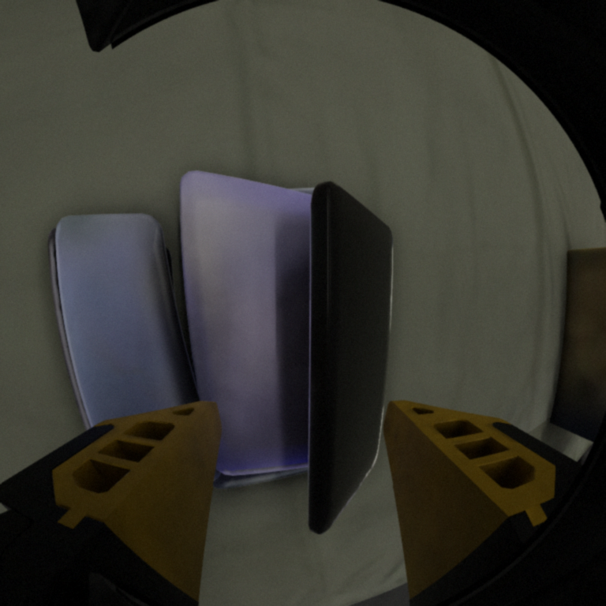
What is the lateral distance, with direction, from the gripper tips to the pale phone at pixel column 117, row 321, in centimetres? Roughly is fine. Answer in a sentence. The sideways correction needed to align the end effector with the pale phone at pixel column 117, row 321 is 9 centimetres to the left.
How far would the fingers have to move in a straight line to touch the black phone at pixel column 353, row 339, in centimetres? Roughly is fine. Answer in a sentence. The gap from the gripper tips to the black phone at pixel column 353, row 339 is around 5 centimetres.
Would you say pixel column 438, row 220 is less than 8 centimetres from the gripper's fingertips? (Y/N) N
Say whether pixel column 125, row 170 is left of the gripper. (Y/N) Y
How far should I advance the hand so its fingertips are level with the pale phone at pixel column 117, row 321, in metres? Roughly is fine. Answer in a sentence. The approach depth from the fingertips to the pale phone at pixel column 117, row 321 is about 0.05 metres.
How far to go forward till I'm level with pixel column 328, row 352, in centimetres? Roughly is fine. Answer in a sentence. To be level with pixel column 328, row 352, the gripper must still advance 2 centimetres.
